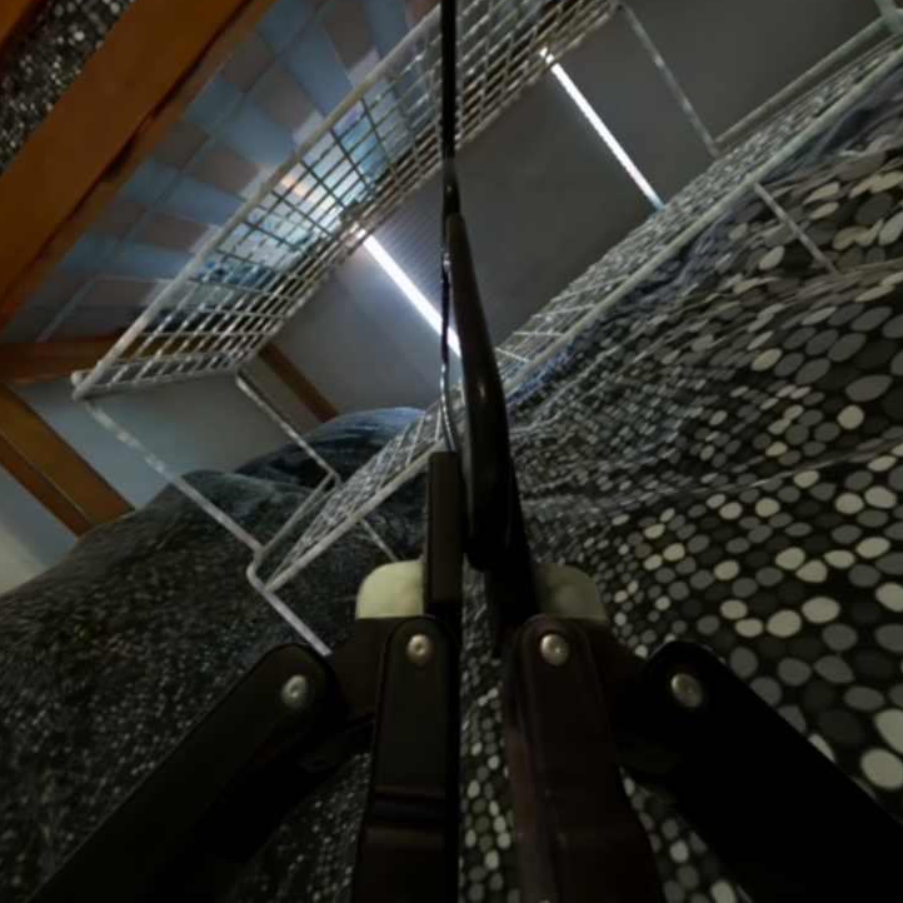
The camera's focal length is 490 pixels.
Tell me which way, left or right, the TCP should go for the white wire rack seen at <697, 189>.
Right.
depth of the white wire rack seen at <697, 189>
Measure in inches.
16.7 inches.
